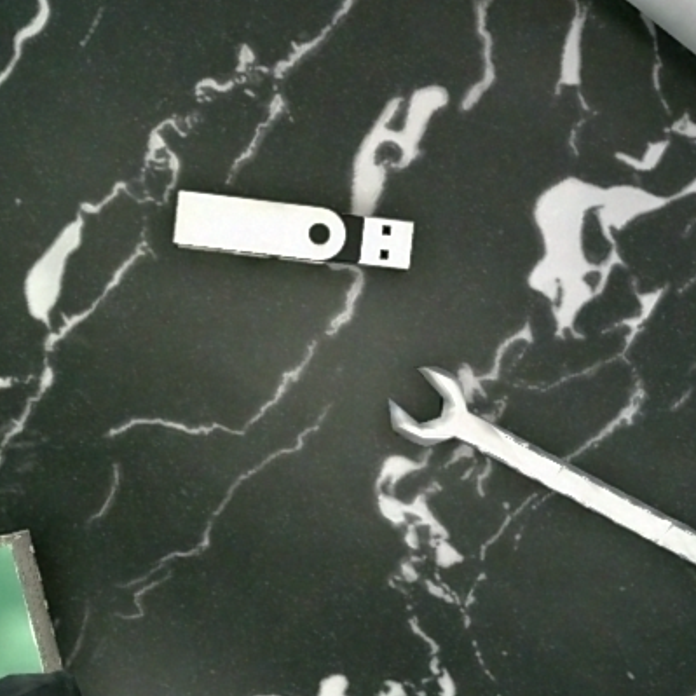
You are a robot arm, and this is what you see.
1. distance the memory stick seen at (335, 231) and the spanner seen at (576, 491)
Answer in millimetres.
about 88 millimeters
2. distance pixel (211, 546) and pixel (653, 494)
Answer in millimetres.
about 113 millimeters
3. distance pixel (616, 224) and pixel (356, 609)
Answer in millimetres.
about 118 millimeters
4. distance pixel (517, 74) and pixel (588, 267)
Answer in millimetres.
about 52 millimeters
